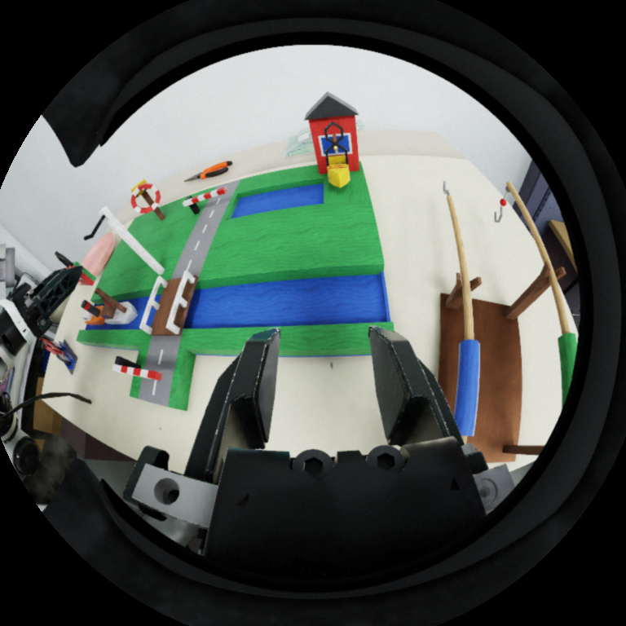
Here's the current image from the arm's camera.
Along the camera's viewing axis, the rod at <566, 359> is 0.098 m out.
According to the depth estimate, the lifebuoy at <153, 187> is 0.328 m from the camera.
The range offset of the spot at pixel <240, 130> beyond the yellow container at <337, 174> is 0.237 m.
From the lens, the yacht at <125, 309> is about 0.302 m away.
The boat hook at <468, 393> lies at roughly 0.144 m from the camera.
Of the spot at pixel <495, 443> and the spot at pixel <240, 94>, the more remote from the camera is the spot at pixel <240, 94>.
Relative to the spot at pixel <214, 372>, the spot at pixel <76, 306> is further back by 0.157 m.
